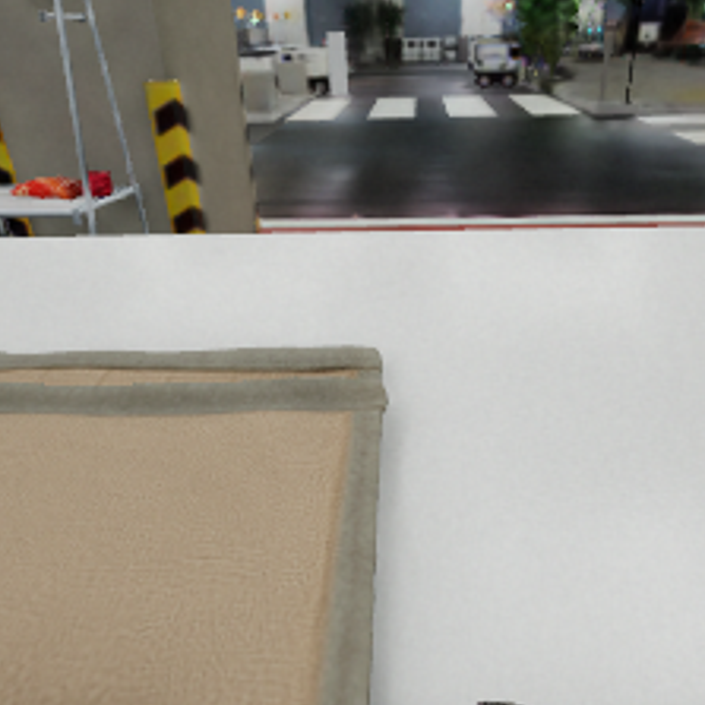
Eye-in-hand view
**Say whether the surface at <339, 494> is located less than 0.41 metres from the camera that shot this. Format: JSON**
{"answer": true}

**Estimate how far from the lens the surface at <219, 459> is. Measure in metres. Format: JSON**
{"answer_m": 0.208}

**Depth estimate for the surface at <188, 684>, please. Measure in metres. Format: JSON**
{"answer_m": 0.147}

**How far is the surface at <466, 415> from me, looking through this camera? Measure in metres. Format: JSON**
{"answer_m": 0.228}

